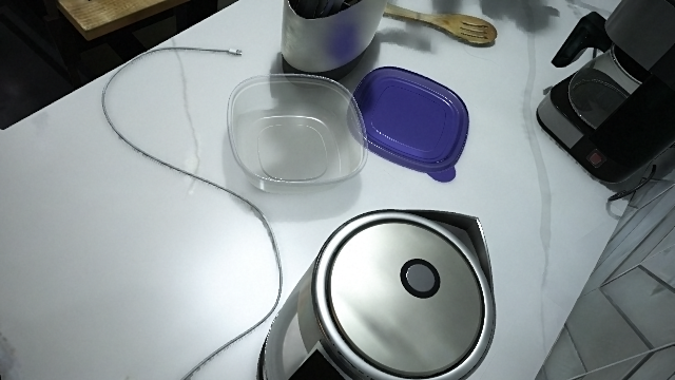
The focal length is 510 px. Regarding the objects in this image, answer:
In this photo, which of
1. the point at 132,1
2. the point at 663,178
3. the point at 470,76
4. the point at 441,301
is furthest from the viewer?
the point at 132,1

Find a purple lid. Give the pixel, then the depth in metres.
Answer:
[424, 136], 0.719 metres

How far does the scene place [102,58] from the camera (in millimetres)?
1829

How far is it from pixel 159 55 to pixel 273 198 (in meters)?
0.27

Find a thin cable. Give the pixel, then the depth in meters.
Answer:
[277,253], 0.572 meters

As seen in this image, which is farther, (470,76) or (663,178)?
(470,76)

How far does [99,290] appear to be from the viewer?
0.52 meters

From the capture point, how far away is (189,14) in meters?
1.21

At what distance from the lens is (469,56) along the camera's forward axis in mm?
833

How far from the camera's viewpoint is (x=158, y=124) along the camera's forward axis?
0.64 metres

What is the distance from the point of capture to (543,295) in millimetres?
626

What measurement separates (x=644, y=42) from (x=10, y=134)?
0.75 meters

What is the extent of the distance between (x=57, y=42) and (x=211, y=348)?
2.672ft

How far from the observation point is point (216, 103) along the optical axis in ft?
2.21

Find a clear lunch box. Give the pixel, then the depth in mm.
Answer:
(323,115), 695 mm

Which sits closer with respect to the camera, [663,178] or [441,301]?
[441,301]

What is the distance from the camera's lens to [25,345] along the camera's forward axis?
18.89 inches

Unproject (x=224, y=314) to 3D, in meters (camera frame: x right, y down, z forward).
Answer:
(-0.118, 0.129, 0.534)

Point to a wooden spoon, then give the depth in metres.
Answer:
(484, 29), 0.863 metres

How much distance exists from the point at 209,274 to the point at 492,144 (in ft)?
1.43

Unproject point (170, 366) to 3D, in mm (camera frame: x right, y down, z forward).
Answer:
(-162, 171, 496)
